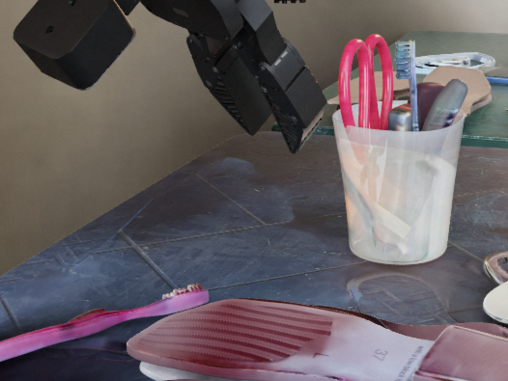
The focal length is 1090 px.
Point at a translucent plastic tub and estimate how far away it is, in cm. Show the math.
Position in the image: (421, 179)
Edges: (342, 182), (453, 188)
Size in pixels = sqrt((453 - 342)^2 + (188 - 182)^2) = 111 px
True size ≈ 9.2 cm
Depth = focal length * true size / size in pixels = 1090 * 9.2 / 111 = 90.3 cm
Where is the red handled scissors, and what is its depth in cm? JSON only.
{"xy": [367, 85], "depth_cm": 89.9}
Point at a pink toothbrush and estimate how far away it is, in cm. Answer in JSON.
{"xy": [41, 339], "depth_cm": 76.5}
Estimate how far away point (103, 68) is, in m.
0.589
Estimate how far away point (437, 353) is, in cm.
60.8
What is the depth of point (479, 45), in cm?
192.7
